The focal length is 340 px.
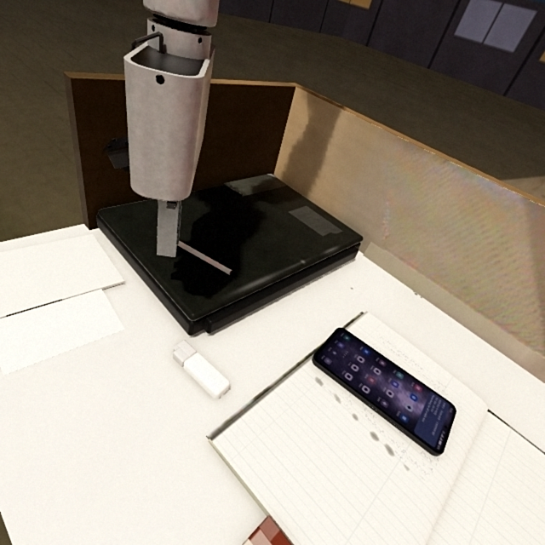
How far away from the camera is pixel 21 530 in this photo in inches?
9.90

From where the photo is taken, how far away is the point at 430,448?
0.354 meters

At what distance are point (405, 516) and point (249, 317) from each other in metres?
0.266

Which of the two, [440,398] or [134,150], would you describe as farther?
[440,398]

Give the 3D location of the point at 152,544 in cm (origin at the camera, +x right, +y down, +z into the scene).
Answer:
(-9.2, 20.7, 26.2)

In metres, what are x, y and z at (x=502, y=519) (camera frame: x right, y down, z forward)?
(0.223, 0.238, 0.333)

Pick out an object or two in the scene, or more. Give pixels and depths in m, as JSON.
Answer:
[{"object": "smartphone", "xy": [348, 366], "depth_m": 0.410}, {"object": "white cigarette", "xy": [188, 248], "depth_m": 0.465}]

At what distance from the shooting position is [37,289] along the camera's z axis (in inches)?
16.05

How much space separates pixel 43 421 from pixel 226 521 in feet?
0.604

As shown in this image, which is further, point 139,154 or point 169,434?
point 169,434

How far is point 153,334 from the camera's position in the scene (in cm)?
40.5

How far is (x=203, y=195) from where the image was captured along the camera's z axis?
0.591 m

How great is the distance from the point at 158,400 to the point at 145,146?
245 millimetres

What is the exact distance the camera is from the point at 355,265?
61.4 centimetres

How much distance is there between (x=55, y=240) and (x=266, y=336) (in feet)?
1.069

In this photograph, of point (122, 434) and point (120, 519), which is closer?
point (120, 519)

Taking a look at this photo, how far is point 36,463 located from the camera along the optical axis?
28.4 centimetres

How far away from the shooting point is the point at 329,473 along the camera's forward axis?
32.0 cm
